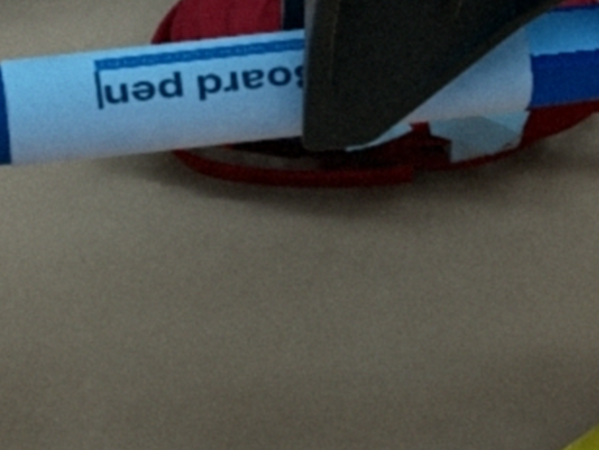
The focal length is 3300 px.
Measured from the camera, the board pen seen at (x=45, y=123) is 560 mm away.
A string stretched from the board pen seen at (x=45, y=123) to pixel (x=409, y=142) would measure 96 mm.
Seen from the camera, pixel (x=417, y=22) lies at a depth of 551 mm.
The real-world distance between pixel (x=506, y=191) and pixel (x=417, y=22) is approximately 90 mm.
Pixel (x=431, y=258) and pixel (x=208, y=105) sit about 75 mm from each other.
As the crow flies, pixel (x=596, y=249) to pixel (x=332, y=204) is 51 mm.
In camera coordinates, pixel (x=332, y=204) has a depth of 633 mm.
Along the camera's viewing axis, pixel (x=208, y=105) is 564 mm out.
